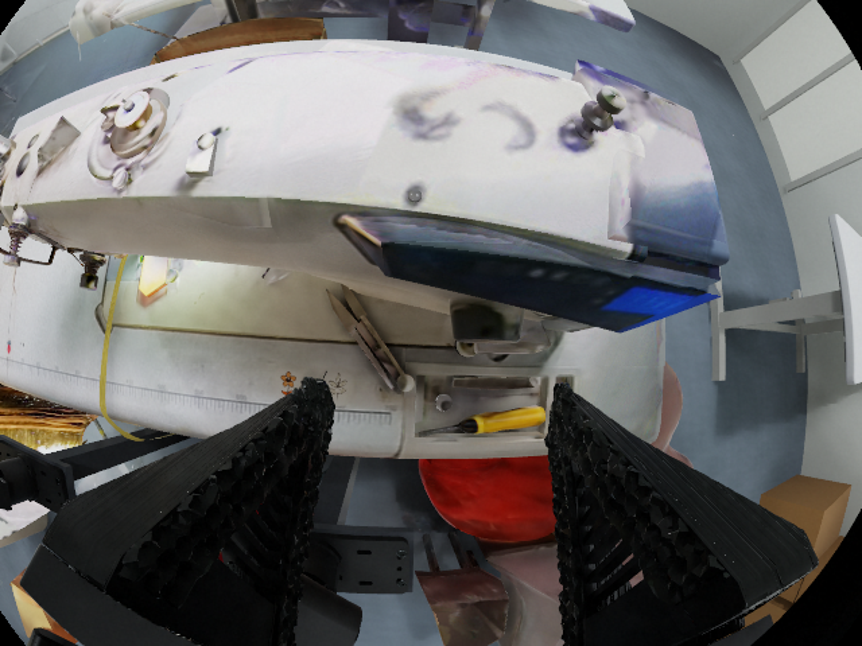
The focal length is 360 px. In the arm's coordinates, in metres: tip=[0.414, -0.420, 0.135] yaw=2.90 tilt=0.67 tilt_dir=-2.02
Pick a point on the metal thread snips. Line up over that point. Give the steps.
Metal thread snips: at (367, 327)
Where the gripper would land: (401, 372)
Offset right in the image ≈ -0.035 m
Offset up in the image ≈ 0.041 m
Image right, in the arm's axes = (cos(yaw), sin(yaw)) = (cos(2.90), sin(2.90)) = (-0.971, 0.239)
Image up, in the arm's axes = (-sin(yaw), cos(yaw)) = (-0.239, -0.971)
Move = offset right · image right + offset up · image up = -0.035 · (-0.971, 0.239) + 0.041 · (-0.239, -0.971) = (0.024, -0.048) m
Goal = tip + move = (0.414, -0.420) + (0.024, -0.048) = (0.438, -0.468) m
Length of the move = √(0.024² + (-0.048)²) = 0.054 m
Lined up already (within 0.02 m)? 0.054 ≥ 0.02, so no
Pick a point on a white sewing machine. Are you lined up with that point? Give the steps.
White sewing machine: at (266, 162)
Where the gripper would land: (401, 372)
Offset right in the image ≈ -0.071 m
Offset up in the image ≈ 0.089 m
Image right, in the arm's axes = (cos(yaw), sin(yaw)) = (cos(2.90), sin(2.90)) = (-0.971, 0.239)
Image up, in the arm's axes = (-sin(yaw), cos(yaw)) = (-0.239, -0.971)
Move = offset right · image right + offset up · image up = -0.071 · (-0.971, 0.239) + 0.089 · (-0.239, -0.971) = (0.048, -0.103) m
Goal = tip + move = (0.414, -0.420) + (0.048, -0.103) = (0.462, -0.523) m
Length of the move = √(0.048² + (-0.103)²) = 0.114 m
Lined up (within 0.02 m)? 0.114 ≥ 0.02, so no
